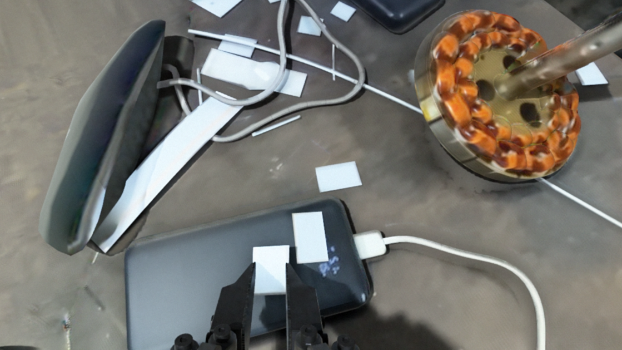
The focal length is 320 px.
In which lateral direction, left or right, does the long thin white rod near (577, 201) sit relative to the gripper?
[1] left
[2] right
[2] right
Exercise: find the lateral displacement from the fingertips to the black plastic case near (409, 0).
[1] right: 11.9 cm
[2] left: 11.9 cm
[1] right: 11.9 cm
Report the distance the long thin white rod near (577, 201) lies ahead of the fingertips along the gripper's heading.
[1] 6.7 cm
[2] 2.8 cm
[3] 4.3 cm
[3] 4.3 cm
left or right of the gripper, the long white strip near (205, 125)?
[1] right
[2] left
[2] left
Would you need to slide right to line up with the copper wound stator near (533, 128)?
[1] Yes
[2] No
[1] Yes
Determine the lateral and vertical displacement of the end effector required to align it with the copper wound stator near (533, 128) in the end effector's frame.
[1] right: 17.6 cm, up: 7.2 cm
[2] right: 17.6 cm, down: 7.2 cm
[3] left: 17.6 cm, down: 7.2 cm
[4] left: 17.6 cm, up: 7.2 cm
[1] right: 17.6 cm, up: 7.2 cm
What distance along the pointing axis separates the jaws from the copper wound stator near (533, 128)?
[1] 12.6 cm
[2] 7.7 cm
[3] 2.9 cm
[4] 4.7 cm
[4] 4.7 cm
